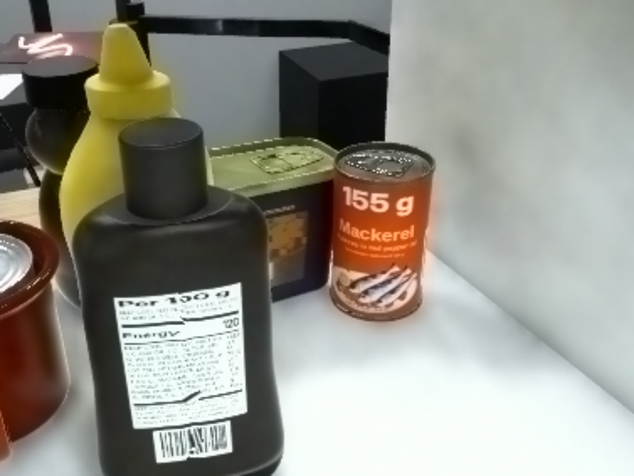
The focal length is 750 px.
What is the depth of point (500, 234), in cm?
41.1
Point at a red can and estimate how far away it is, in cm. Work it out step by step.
Pixel: (365, 248)
Edges: (380, 321), (384, 141)
Size in the image = √((384 − 380)² + (321 − 141)²) = 180 px
True size ≈ 10.0 cm
Depth = focal length × true size ÷ size in the image = 750 × 10.0 ÷ 180 = 41.7 cm
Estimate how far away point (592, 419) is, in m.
0.346
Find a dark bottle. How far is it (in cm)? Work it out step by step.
Pixel: (165, 414)
Edges: (89, 356), (272, 339)
Size in the image = √((272 − 89)² + (356 − 339)²) = 184 px
True size ≈ 6.8 cm
Depth = focal length × true size ÷ size in the image = 750 × 6.8 ÷ 184 = 27.7 cm
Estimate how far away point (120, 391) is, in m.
0.280
